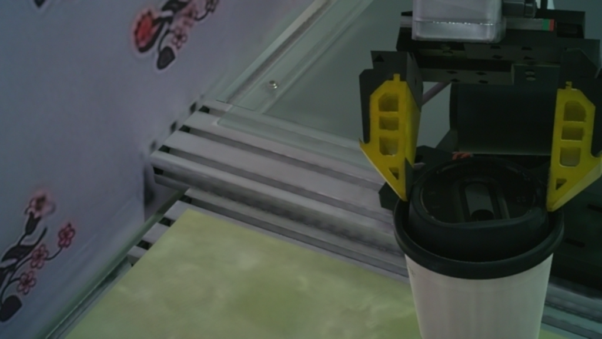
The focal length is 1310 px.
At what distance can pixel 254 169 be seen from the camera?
42.13 inches

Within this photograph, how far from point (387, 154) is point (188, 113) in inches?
17.86

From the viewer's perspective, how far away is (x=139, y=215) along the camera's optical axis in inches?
44.06

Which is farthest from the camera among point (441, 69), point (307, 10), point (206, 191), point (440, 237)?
point (307, 10)

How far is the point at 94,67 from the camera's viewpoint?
101.7cm

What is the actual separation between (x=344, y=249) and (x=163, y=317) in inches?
6.19

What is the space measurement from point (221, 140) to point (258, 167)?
0.061 meters

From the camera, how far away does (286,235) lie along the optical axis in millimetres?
1041

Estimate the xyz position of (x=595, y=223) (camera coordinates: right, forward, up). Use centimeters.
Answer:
(21.2, 93.8, -3.9)

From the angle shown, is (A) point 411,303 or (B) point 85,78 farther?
(B) point 85,78

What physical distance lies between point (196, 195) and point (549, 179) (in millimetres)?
459

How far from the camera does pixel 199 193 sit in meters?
1.080

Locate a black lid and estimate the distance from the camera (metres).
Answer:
[468,241], 0.664 metres

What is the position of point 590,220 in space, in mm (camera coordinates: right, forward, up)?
(208, 941, -37)

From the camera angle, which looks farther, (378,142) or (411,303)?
(411,303)

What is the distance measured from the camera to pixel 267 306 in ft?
3.096

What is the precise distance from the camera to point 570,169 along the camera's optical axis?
0.669 m

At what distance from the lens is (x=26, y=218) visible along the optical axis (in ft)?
3.257
